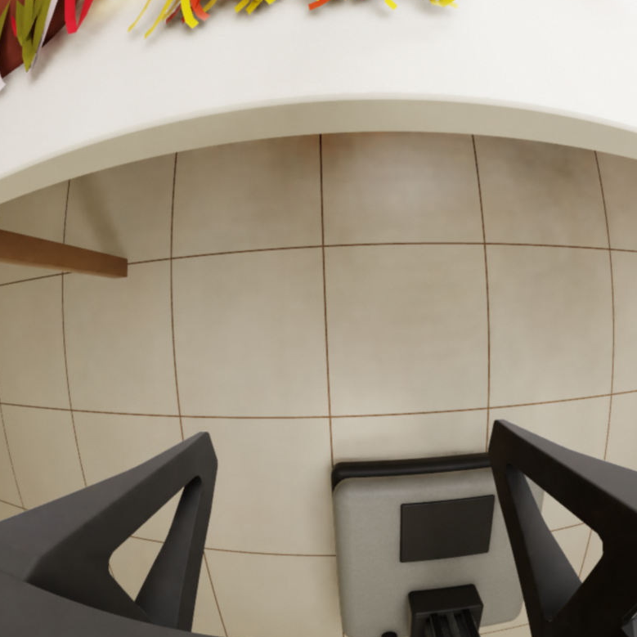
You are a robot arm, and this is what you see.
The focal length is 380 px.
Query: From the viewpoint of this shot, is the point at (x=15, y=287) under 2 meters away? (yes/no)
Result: Yes.
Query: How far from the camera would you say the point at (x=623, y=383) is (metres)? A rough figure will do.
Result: ~0.80 meters.
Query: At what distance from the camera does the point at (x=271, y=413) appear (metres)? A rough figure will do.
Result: ~0.89 meters.
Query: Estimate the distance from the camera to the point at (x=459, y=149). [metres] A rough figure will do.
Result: ~0.84 meters.
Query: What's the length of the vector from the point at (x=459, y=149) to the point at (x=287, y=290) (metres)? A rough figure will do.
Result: ~0.56 meters.
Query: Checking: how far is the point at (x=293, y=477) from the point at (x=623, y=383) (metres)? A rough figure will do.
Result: ~0.94 meters.
